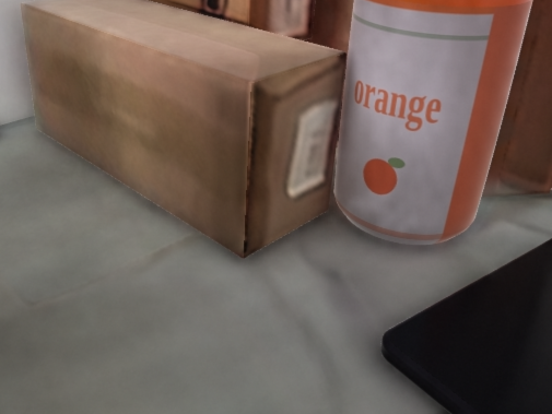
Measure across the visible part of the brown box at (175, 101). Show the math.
True span ≈ 13.7 cm
Edge pixels: (150, 200), (198, 14)
Span in pixels = sqrt((198 - 150)^2 + (200 - 14)^2) = 192 px
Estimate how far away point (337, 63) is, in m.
0.35
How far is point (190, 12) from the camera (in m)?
0.44
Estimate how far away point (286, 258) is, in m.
0.35
